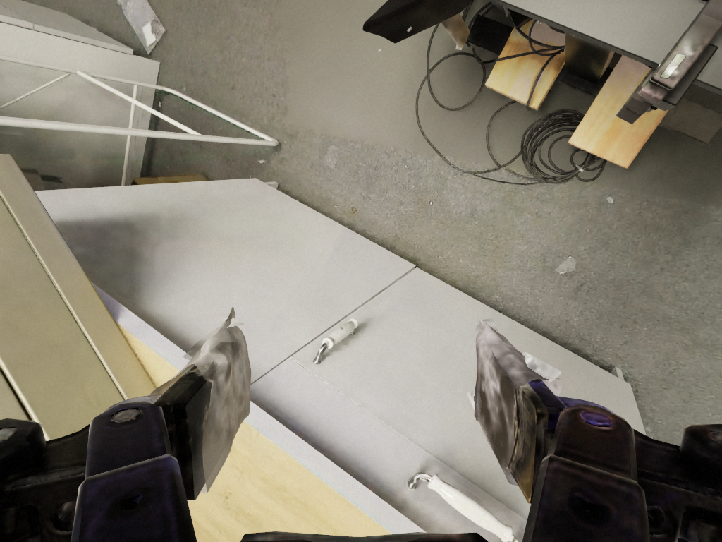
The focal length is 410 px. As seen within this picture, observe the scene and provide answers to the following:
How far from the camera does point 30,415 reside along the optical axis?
41.9 centimetres

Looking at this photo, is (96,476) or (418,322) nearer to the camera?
(96,476)

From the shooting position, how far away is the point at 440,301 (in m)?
1.025

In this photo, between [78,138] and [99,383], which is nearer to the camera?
[99,383]

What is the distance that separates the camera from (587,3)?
0.342 meters

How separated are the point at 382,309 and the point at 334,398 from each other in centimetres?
32.0

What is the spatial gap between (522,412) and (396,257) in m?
1.090

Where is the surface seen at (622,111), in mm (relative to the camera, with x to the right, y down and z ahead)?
(254, -155, 399)

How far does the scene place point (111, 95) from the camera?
1469mm

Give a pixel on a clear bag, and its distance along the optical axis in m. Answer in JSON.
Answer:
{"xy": [147, 24], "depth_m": 1.534}

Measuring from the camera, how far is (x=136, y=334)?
524 mm

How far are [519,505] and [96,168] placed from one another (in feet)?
5.705

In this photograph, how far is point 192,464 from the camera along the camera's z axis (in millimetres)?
84

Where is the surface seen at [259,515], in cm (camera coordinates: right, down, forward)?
(-12.3, 29.6, 49.8)

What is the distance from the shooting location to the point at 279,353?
2.059 ft

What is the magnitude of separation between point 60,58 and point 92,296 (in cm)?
118.4

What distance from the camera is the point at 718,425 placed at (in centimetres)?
7.2

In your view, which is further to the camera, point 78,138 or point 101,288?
point 78,138
